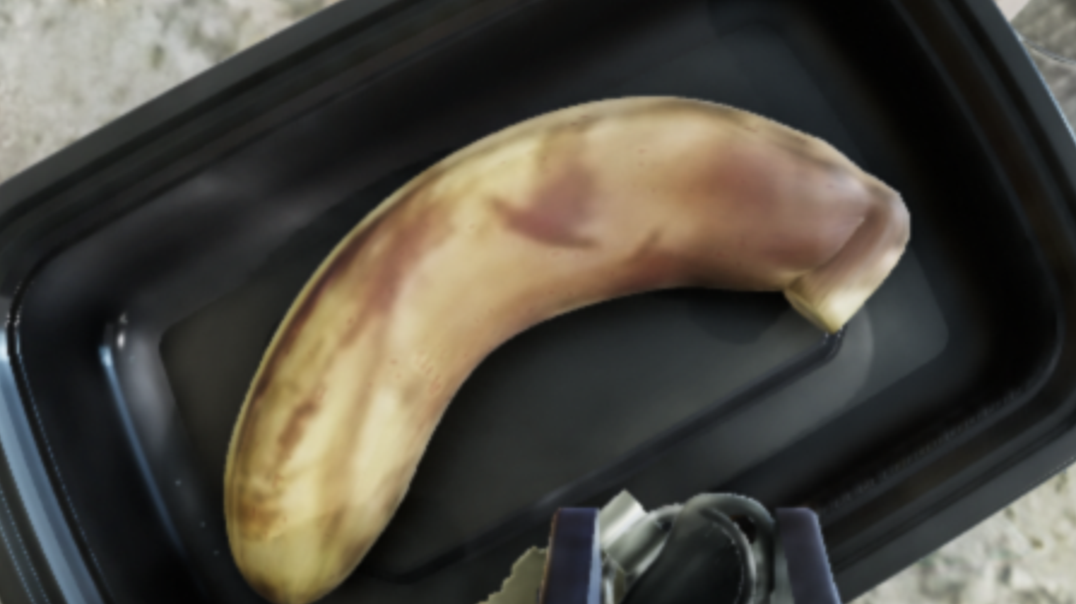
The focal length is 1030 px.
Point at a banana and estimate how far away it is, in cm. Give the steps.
Position in the image: (516, 241)
Edge pixels: (226, 457), (830, 147)
Span in pixels = √((830 − 226)² + (457 − 147)²) = 679 px
Physical span ≈ 13.9 cm
Depth = focal length × physical span / span in pixels = 1030 × 13.9 / 679 = 21.1 cm
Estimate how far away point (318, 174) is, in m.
0.24
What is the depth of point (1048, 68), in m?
1.25
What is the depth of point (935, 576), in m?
0.24
